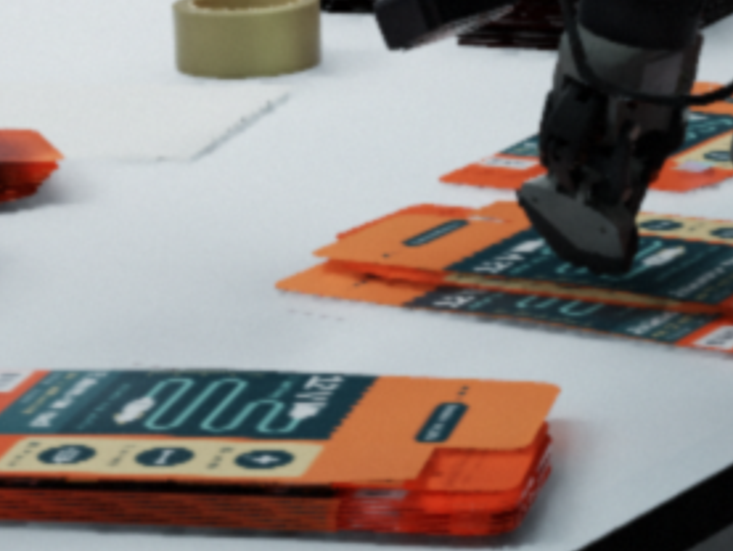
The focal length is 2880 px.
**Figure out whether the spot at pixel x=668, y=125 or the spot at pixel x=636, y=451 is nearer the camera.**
The spot at pixel x=636, y=451

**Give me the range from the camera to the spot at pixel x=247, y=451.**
1.15 meters

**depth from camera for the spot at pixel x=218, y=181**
1.69 meters

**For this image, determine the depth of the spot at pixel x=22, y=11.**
2.28 meters

